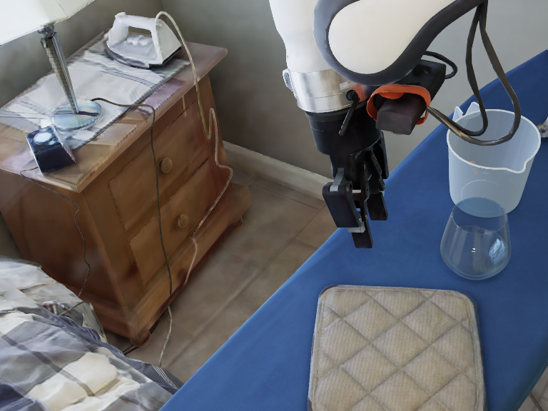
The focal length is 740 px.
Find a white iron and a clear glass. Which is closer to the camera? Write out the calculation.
White iron: at (119, 43), depth ≈ 208.2 cm
Clear glass: at (475, 225), depth ≈ 104.4 cm
Comparison: 104.4 < 208.2
Answer: clear glass
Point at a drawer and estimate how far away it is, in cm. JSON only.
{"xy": [182, 133], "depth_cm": 207.8}
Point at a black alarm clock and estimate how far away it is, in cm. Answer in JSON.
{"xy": [48, 150], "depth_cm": 170.2}
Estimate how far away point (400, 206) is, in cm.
113.8
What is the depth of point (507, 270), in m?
1.02
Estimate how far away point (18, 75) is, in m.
2.09
